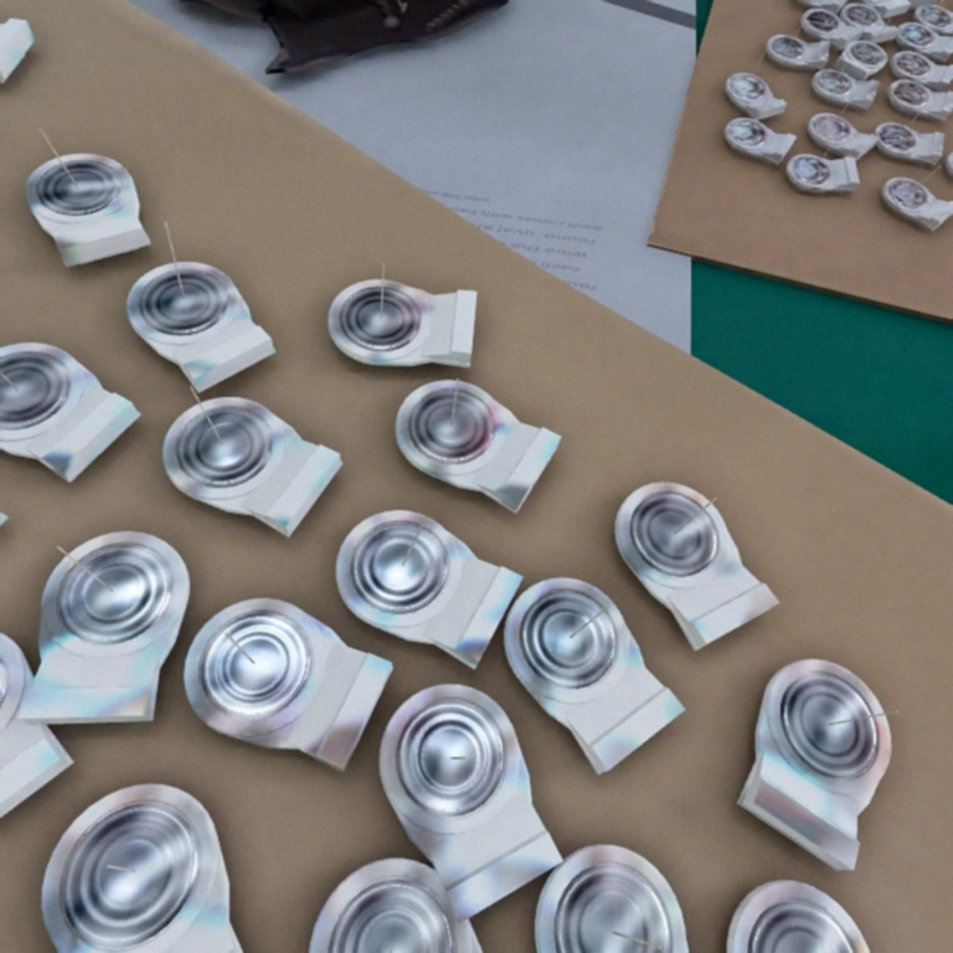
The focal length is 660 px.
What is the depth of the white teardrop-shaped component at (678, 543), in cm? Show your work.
Physical size ≈ 2.9 cm
Opposite edges: (643, 486), (732, 630)
Size in the image = √((732 − 643)² + (630 − 486)²) = 169 px
Distance from the camera = focal length × physical size / size in the image = 660 × 2.9 / 169 = 11.3 cm
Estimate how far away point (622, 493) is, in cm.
12.8
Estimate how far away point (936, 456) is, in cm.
24.3
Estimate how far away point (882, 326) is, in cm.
26.8
